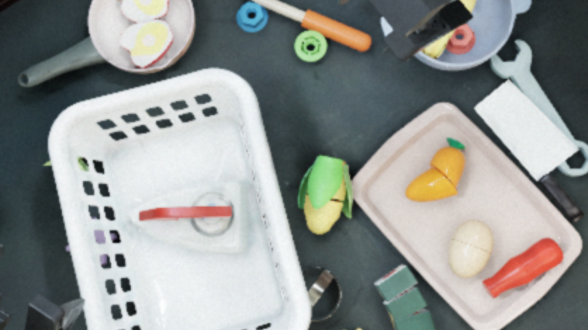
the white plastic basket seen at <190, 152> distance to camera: 75.6 centimetres
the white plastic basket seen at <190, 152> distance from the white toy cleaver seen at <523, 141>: 35.8 centimetres
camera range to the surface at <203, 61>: 77.5 centimetres
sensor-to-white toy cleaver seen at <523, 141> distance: 74.2 centimetres
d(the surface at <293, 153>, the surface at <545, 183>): 26.9 centimetres
